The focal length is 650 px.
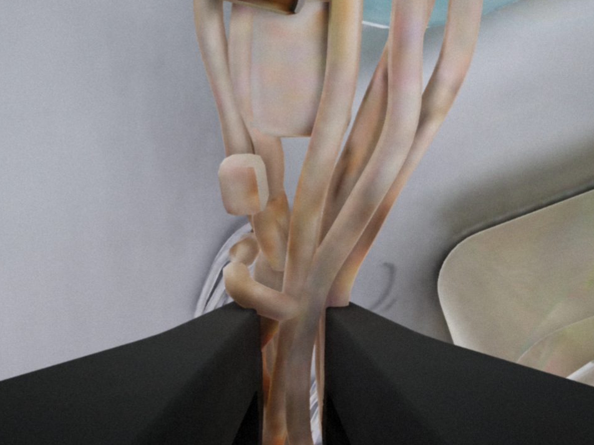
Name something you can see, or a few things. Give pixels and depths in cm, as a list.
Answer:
- orange-beige cable (271, 72): 7.2 cm

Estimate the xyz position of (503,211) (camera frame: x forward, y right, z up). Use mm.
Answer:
(312, 99, 5)

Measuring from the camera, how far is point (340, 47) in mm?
65

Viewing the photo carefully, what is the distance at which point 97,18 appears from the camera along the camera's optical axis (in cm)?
27.6

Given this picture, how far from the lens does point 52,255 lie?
30.7 cm

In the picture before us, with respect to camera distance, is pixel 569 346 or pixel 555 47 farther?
pixel 555 47

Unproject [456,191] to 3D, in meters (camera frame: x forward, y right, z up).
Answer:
(0.308, 0.075, 0.015)

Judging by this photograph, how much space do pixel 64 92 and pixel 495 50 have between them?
0.19 m

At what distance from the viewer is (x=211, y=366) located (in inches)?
1.79

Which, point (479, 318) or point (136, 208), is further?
point (136, 208)

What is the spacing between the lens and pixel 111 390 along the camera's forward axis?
3.7 cm

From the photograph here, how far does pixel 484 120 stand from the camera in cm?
29.8

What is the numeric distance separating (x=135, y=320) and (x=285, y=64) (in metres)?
0.27

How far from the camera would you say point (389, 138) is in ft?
0.22

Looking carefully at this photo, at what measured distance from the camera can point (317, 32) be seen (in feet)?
0.23

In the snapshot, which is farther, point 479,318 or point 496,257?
point 496,257

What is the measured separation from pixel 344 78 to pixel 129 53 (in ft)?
0.77

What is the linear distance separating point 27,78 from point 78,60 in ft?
0.08
